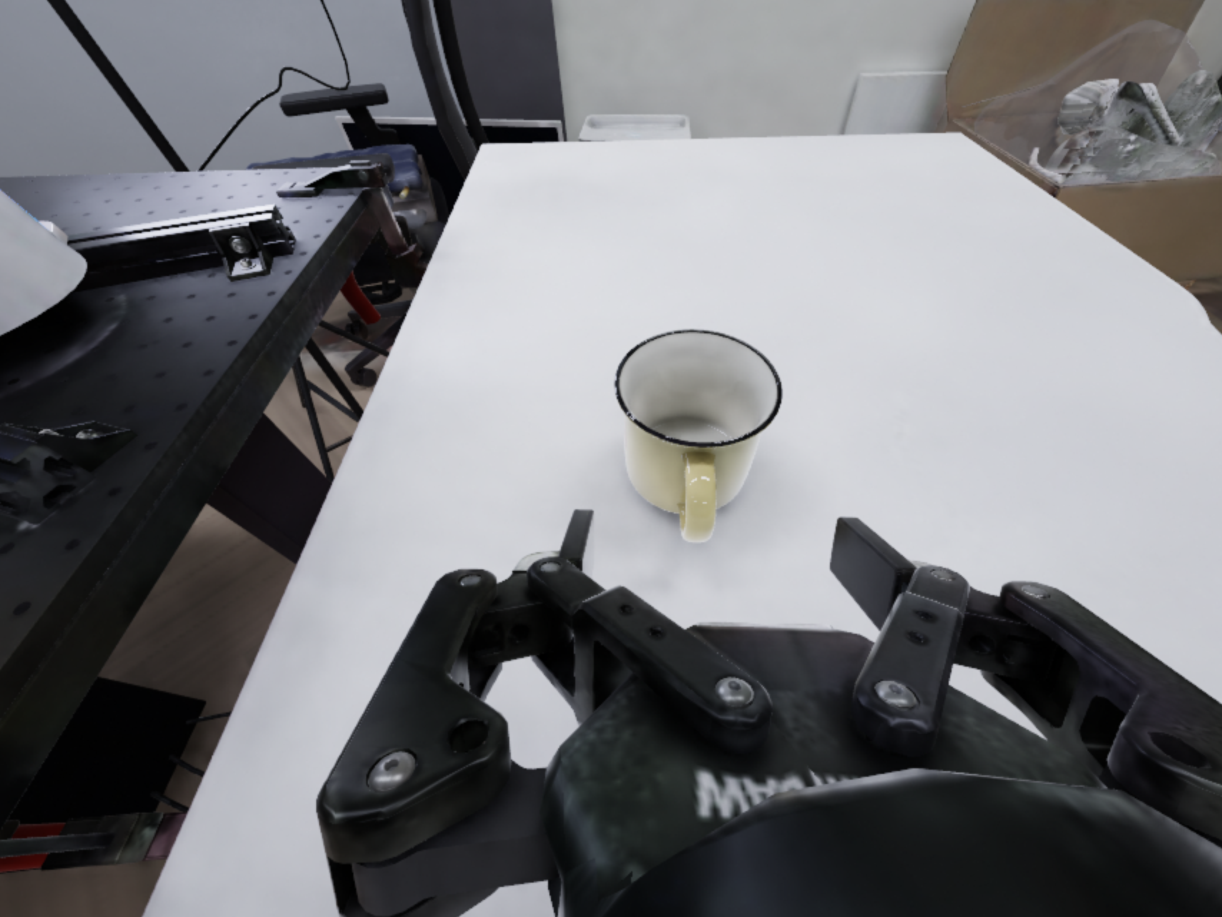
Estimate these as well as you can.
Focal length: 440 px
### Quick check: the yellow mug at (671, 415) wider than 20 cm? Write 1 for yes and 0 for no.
0

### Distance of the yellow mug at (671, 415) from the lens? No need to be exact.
Approx. 34 cm

